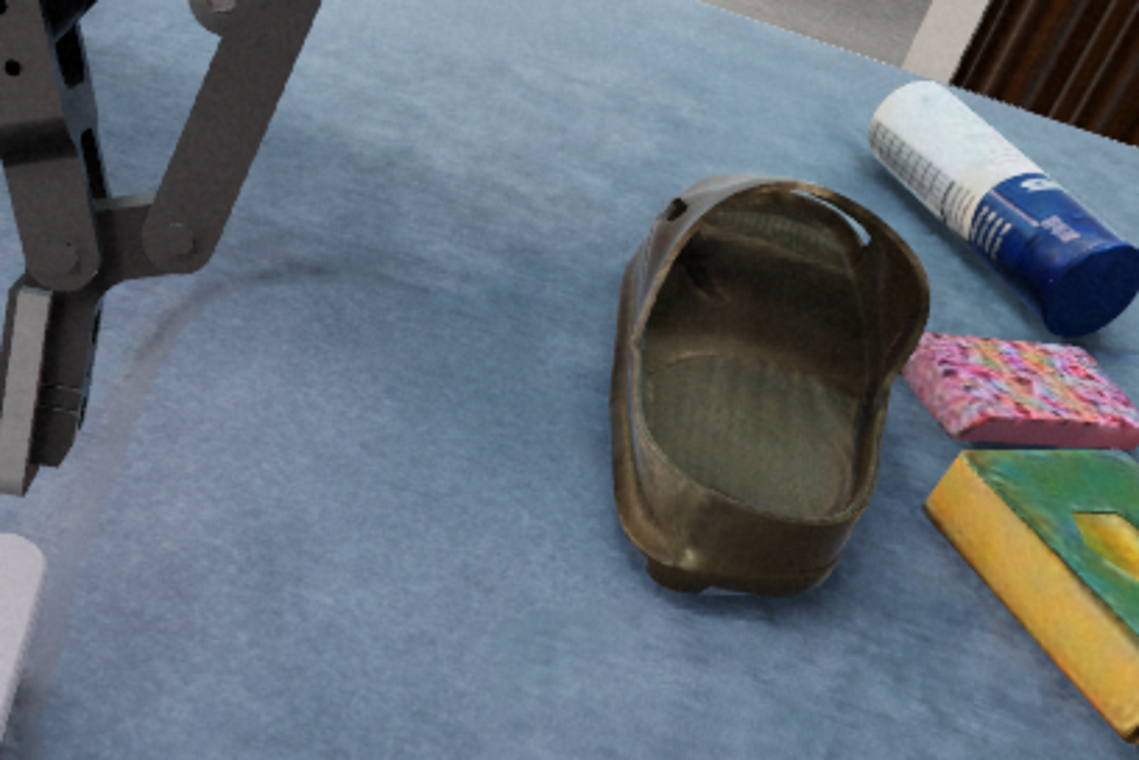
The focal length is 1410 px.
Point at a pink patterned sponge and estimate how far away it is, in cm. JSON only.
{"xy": [981, 373], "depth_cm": 61.2}
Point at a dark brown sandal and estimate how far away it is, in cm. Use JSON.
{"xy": [730, 275], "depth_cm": 61.0}
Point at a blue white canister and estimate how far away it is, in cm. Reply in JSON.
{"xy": [1017, 202], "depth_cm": 70.1}
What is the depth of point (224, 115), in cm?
22.4
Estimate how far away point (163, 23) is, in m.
0.710
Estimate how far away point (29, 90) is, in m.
0.215
